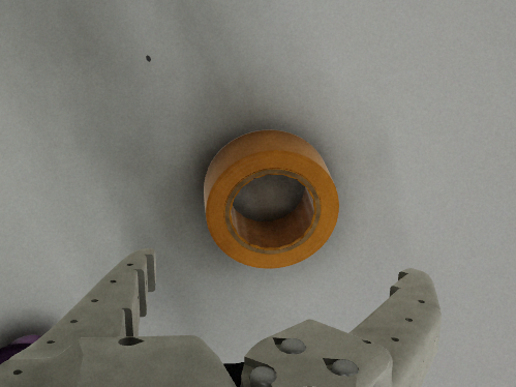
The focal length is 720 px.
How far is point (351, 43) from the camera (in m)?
0.222
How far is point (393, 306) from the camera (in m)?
0.167
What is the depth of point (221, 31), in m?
0.219
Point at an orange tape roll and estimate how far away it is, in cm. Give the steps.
Location: (289, 240)
Opposite edges: (262, 130), (279, 267)
Apparent size = √((279 − 262)² + (267 − 130)²) = 138 px
True size ≈ 4.4 cm
Distance from the camera = focal length × true size / apparent size = 720 × 4.4 / 138 = 23.0 cm
